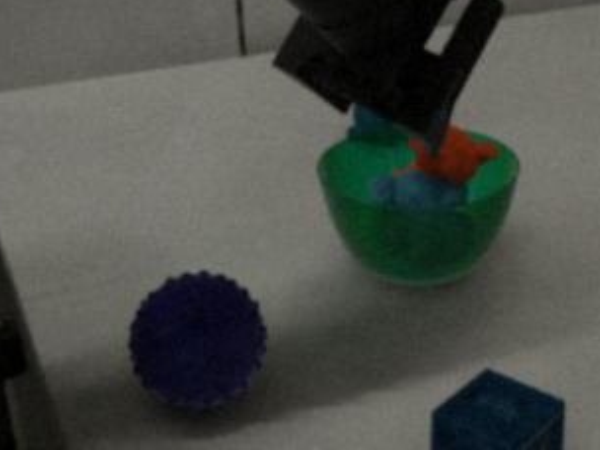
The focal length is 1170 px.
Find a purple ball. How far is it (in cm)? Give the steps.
Location: (200, 362)
Opposite edges: (128, 348), (266, 332)
Size in the image = √((266 − 128)² + (348 − 332)²) = 139 px
Actual size ≈ 8.3 cm
Distance = focal length × actual size ÷ size in the image = 1170 × 8.3 ÷ 139 = 69.9 cm
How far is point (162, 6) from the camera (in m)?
1.287
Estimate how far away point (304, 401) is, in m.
0.740
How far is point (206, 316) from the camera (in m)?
0.694
